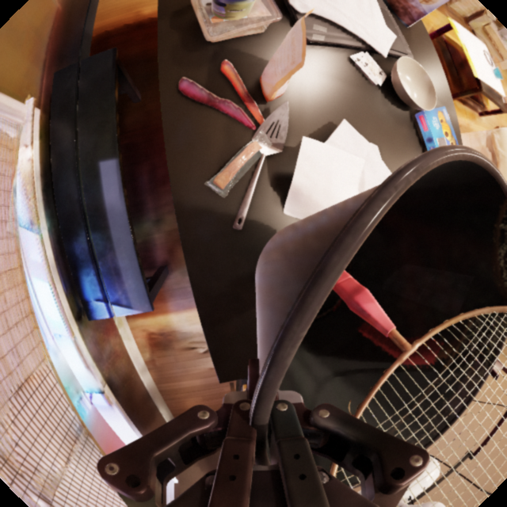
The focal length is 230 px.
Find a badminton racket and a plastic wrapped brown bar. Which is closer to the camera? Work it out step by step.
Badminton racket: pixel (364, 301), depth ≈ 20.6 cm
Plastic wrapped brown bar: pixel (258, 148), depth ≈ 40.9 cm
Compare the depths: 20.6 < 40.9
Closer to the camera: badminton racket
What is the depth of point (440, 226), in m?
0.185
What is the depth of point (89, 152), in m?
0.601
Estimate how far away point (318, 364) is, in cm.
28.1
